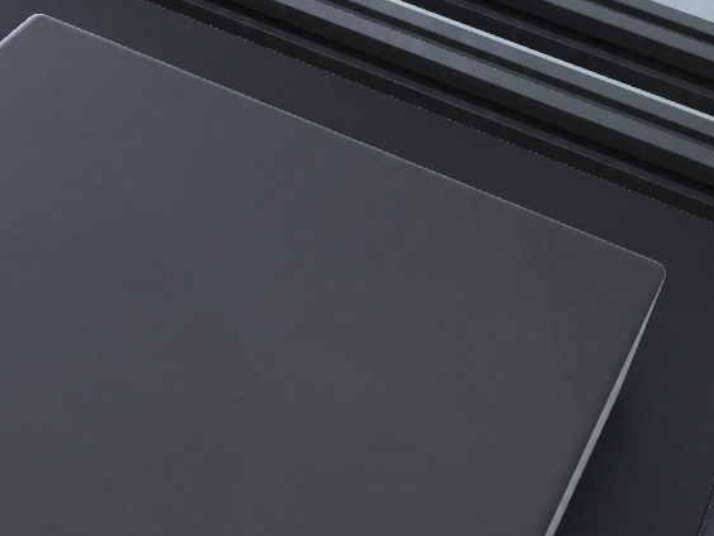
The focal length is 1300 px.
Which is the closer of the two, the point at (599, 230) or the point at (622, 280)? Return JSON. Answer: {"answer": "point at (622, 280)"}
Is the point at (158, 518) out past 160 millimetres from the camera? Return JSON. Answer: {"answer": true}
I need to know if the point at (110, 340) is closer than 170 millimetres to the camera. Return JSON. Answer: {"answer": false}
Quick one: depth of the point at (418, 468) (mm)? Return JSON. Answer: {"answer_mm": 376}
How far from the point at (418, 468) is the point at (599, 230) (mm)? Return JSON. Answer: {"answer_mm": 208}
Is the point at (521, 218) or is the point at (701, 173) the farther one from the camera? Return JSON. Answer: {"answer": "point at (701, 173)"}
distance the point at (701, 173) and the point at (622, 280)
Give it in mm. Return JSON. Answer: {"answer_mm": 140}
